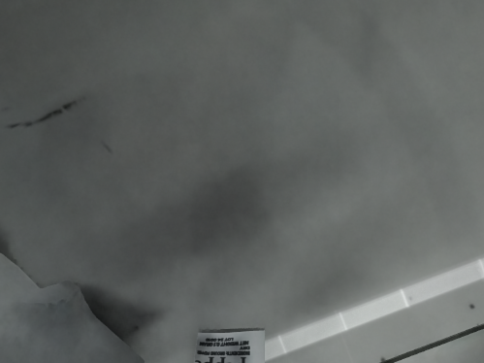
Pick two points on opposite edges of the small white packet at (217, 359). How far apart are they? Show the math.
Physical size ≈ 2.9 cm
Edges: (193, 359), (264, 359)
Apparent size = 264 - 193 = 71 px
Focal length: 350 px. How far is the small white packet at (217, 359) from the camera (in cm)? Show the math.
Distance from the camera = focal length · physical size / apparent size = 350 · 2.9 / 71 = 14.3 cm
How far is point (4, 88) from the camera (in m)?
0.140
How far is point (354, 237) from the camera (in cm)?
14.1
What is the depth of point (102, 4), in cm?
13.9
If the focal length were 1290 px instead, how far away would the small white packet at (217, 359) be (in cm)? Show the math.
Distance from the camera = focal length · physical size / apparent size = 1290 · 2.9 / 71 = 52.7 cm
